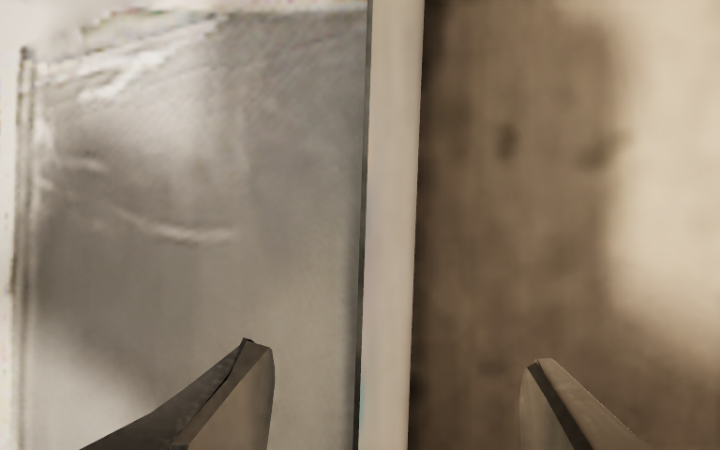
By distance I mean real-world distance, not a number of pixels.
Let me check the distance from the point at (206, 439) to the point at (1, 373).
161 mm
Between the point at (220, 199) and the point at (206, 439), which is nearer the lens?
The point at (206, 439)
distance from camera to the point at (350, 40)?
206 mm
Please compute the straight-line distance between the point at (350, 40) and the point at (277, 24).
20 mm
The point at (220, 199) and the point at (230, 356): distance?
89 mm
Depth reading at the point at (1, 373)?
237 mm
